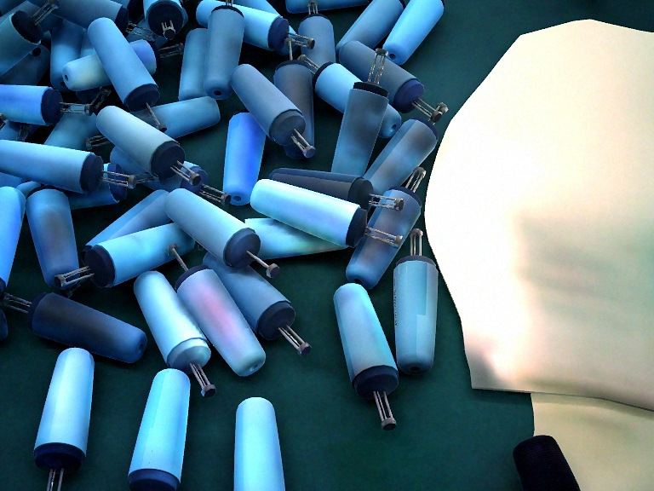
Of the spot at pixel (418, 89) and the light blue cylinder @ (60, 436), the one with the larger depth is the spot at pixel (418, 89).
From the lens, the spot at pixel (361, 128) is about 78.8 cm away.
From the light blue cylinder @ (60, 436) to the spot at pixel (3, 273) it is 15.1 cm.
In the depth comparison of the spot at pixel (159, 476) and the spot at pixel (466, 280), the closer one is the spot at pixel (159, 476).
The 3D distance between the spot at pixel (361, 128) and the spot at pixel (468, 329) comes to 20.0 cm.
